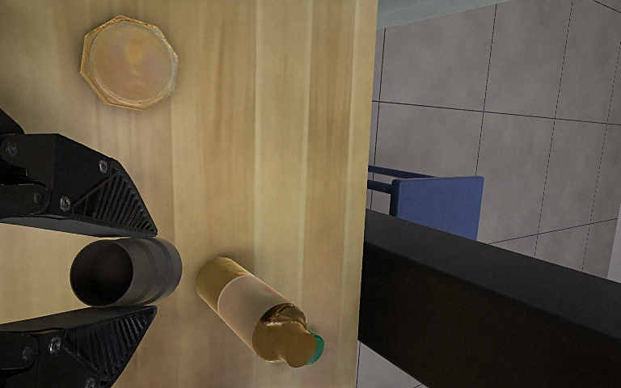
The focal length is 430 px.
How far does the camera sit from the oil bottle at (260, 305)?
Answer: Roughly 0.312 meters
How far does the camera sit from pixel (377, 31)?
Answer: Roughly 1.411 meters
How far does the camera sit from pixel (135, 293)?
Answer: Roughly 0.172 meters
